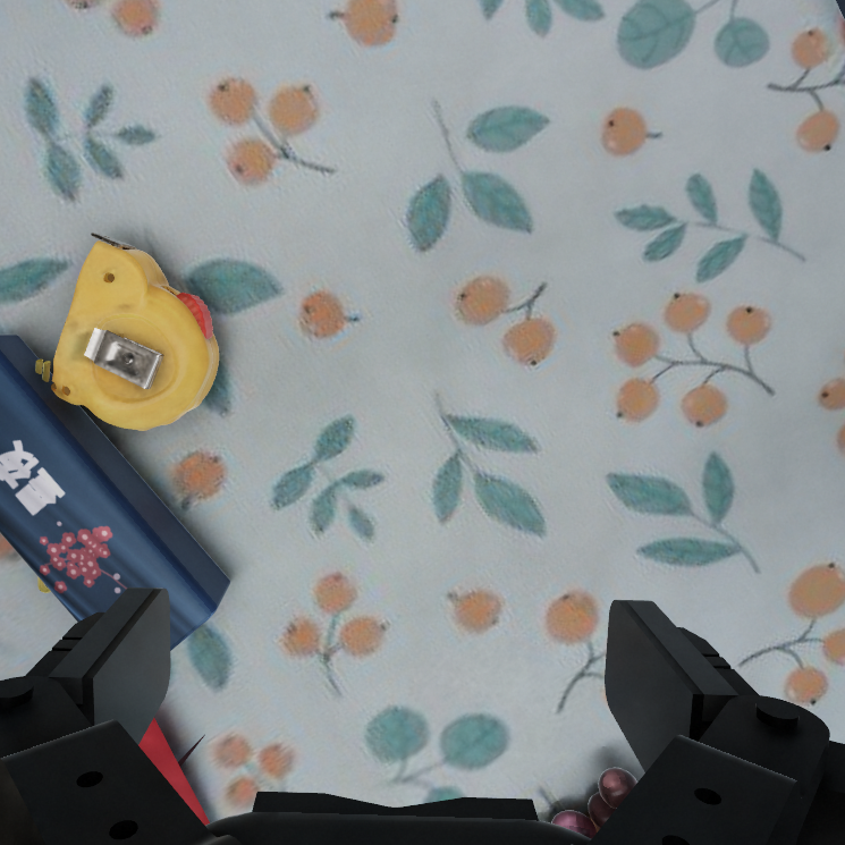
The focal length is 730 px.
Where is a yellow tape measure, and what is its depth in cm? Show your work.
Location: (115, 324)
Opposite edges: (117, 426), (163, 272)
Size in pixels = sqrt((163 - 117)**2 + (426 - 272)**2) = 161 px
Physical size ~ 7.4 cm
Distance from the camera = focal length * physical size / size in pixels = 730 * 7.4 / 161 = 33.6 cm
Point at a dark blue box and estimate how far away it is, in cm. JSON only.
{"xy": [82, 489], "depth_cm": 31.8}
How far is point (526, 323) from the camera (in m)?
0.35
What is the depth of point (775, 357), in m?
0.35
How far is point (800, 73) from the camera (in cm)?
32.9
